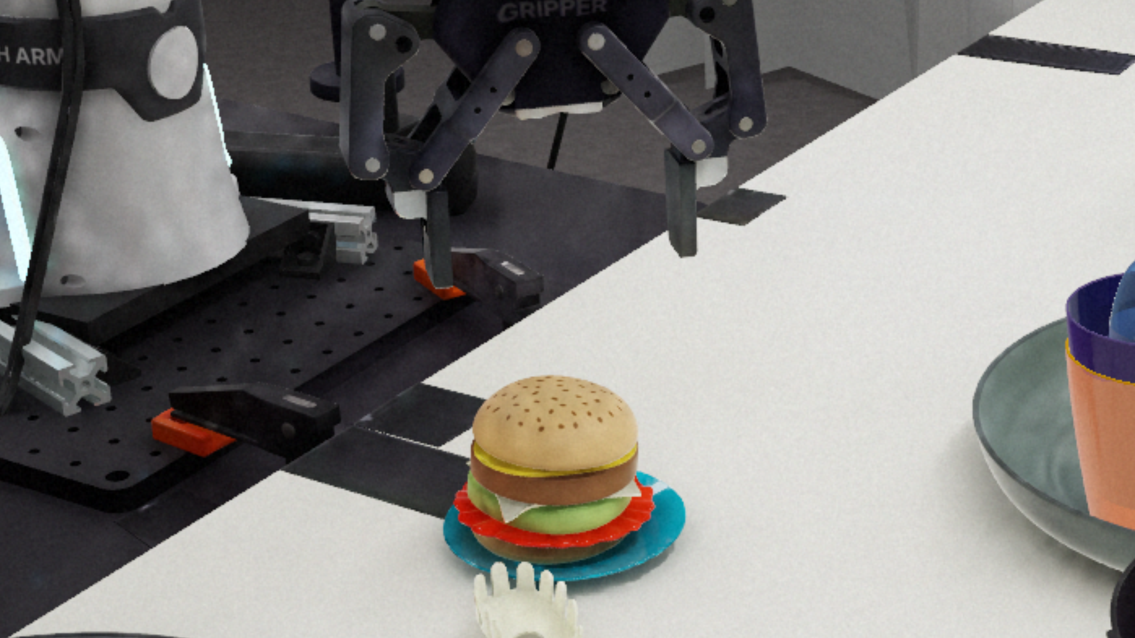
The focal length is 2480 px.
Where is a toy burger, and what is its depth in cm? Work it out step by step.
Location: (564, 510)
Endpoints: (525, 378), (568, 561)
Size in pixels = √((568 − 525)² + (561 − 378)²) = 188 px
Physical size ≈ 7.6 cm
Depth = focal length × physical size ÷ size in pixels = 2480 × 7.6 ÷ 188 = 100.3 cm
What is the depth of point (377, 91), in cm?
84.4
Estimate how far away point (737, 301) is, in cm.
124.5
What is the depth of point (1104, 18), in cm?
168.0
